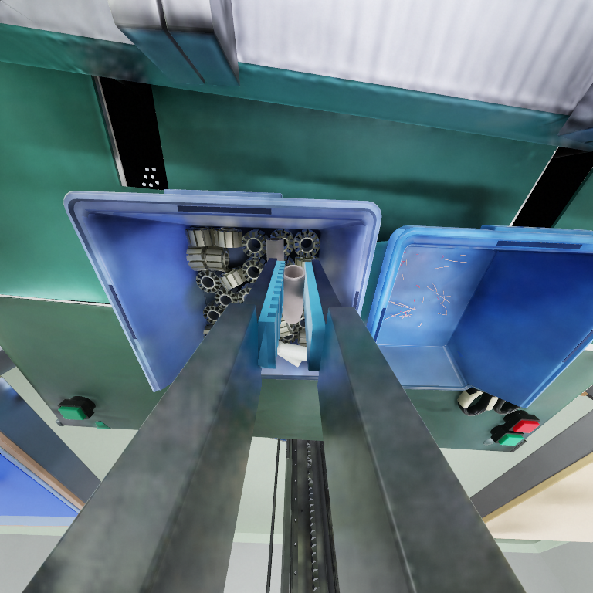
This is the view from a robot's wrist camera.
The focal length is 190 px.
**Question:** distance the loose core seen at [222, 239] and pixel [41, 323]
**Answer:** The distance is about 0.200 metres.

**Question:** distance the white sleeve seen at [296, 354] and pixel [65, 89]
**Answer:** The distance is about 0.204 metres.

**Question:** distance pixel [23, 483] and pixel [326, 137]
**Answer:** The distance is about 0.809 metres.

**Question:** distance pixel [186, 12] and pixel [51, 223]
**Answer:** The distance is about 0.170 metres.

